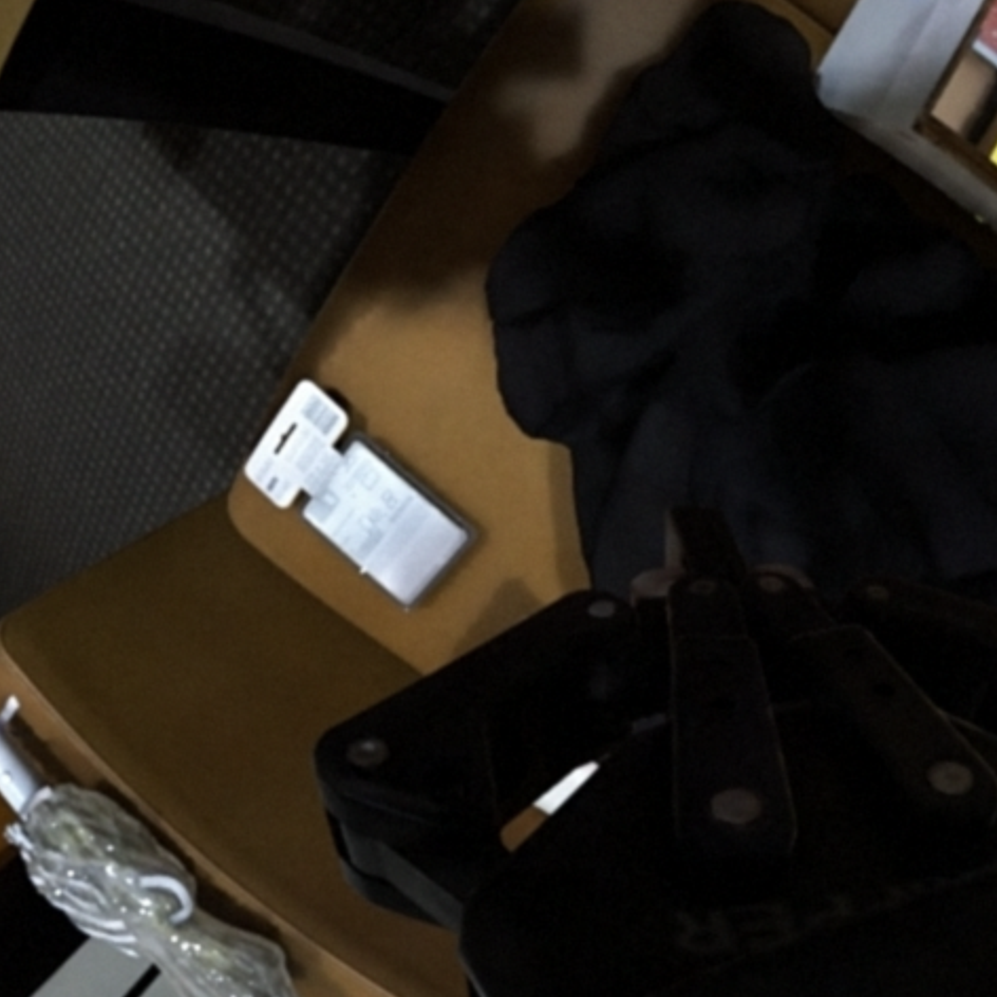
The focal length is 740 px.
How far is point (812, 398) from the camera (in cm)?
33.1
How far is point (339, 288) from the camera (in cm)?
52.8
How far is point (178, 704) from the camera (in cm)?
42.6
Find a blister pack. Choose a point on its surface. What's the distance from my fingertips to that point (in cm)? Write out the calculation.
Where the fingertips would meet: at (691, 543), depth ~ 17.1 cm
Blister pack: at (379, 499), depth ~ 51.7 cm
Forward = object depth - fingertip depth = 51.7 - 17.1 = 34.6 cm
Right of the fingertips ~ -17.1 cm
Down from the fingertips ~ 3.8 cm
Distance = sqrt(forward**2 + right**2 + down**2) = sqrt(34.6**2 + (-17.1)**2 + 3.8**2) = 38.8 cm
